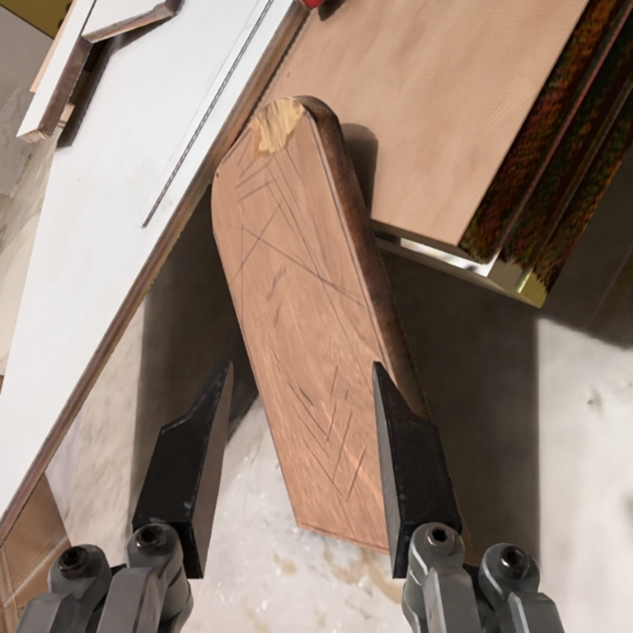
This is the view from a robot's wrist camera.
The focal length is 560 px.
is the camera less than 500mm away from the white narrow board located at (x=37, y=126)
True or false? False.
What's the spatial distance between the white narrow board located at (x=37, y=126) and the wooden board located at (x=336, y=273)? 581mm.
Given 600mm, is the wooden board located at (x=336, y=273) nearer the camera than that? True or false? True.
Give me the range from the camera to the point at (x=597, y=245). 326mm.
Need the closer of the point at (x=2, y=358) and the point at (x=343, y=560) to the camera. The point at (x=343, y=560).
